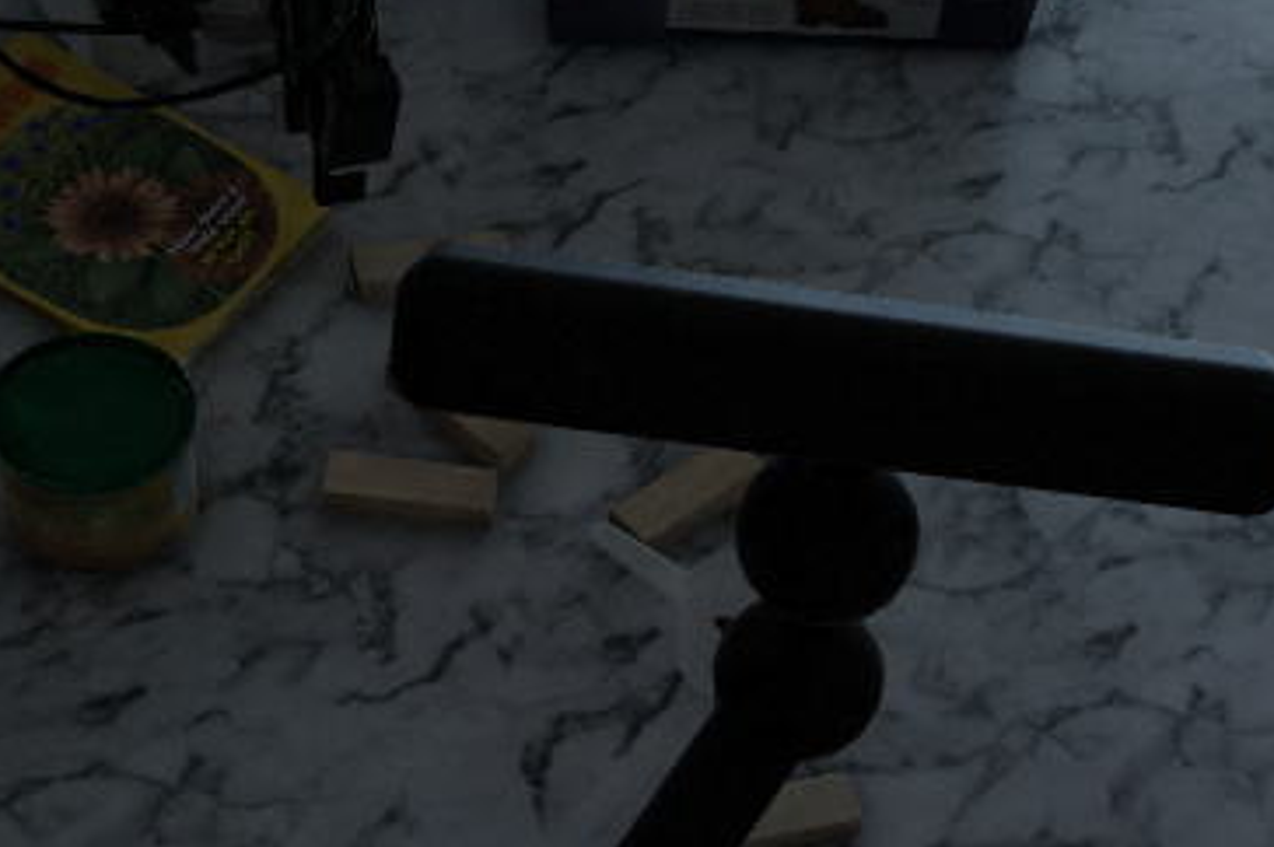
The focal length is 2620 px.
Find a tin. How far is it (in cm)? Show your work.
Pixel: (103, 544)
Edge pixels: (0, 515), (195, 505)
Size in pixels = √((195 − 0)² + (515 − 505)²) = 195 px
Real size ≈ 8.1 cm
Distance = focal length × real size / size in pixels = 2620 × 8.1 / 195 = 108.8 cm
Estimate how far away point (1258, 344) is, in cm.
134.8
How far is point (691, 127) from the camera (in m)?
1.375
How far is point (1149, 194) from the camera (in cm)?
140.3
